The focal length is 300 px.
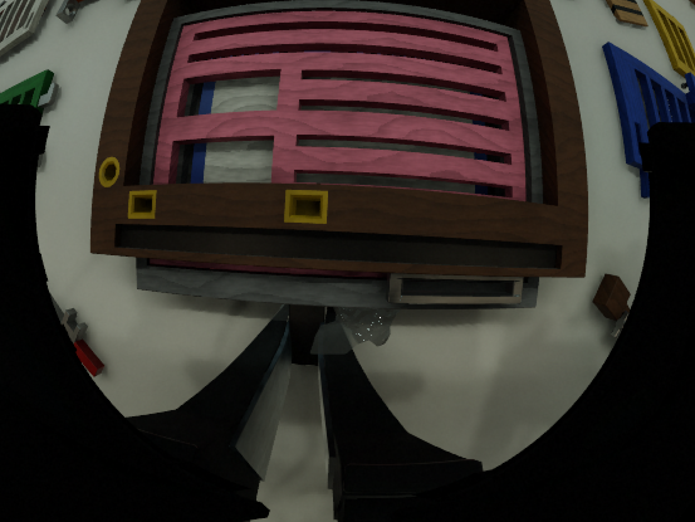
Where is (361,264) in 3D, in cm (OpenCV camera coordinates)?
(0.4, 0.1, 9.2)

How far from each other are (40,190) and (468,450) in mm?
292

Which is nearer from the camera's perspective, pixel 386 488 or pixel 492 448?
pixel 386 488

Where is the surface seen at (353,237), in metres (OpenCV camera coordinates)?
(0.002, -0.007, 0.095)

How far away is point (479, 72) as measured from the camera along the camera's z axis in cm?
9.8

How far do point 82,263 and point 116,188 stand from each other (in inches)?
2.80

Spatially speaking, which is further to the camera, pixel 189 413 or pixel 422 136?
pixel 422 136

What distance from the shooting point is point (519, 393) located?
0.427ft

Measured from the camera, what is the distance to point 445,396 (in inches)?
5.07

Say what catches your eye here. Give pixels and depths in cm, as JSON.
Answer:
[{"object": "pink grate", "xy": [509, 144], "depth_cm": 10.1}, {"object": "dark brown block", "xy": [612, 289], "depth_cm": 11.4}]

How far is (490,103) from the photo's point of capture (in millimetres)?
99

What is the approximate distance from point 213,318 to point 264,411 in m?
0.061

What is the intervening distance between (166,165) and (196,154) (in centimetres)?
1.3

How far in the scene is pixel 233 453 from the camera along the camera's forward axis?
6.0 cm

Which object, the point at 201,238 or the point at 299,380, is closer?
the point at 201,238

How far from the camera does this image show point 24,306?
0.010m

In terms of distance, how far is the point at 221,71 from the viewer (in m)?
0.096

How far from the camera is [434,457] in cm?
4.9
